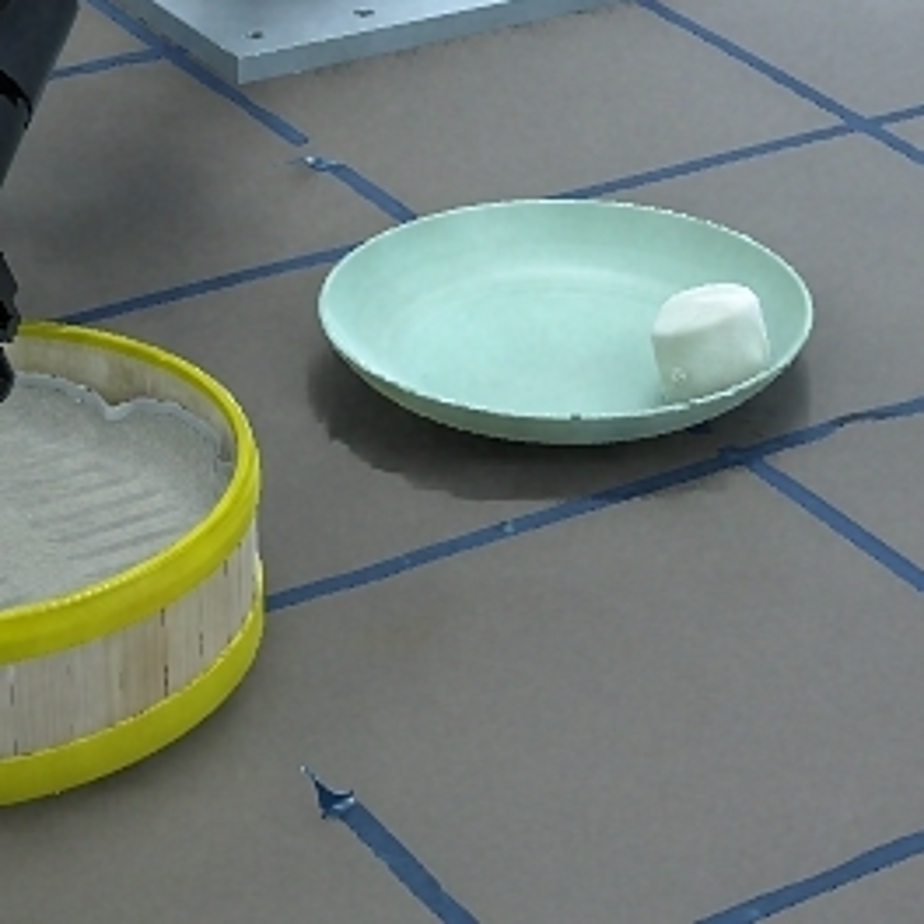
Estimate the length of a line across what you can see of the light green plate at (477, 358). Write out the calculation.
True span ≈ 19.6 cm
Edges: (322, 322), (811, 322)
Apparent span = 811 − 322 = 489 px
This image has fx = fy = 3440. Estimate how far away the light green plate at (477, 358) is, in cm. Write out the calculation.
Depth = focal length × true span ÷ apparent span = 3440 × 19.6 ÷ 489 = 137.9 cm
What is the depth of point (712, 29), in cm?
175.5
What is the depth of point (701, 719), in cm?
116.4
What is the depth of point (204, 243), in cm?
148.6
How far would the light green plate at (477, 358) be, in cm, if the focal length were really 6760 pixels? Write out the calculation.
Depth = focal length × true span ÷ apparent span = 6760 × 19.6 ÷ 489 = 271.0 cm
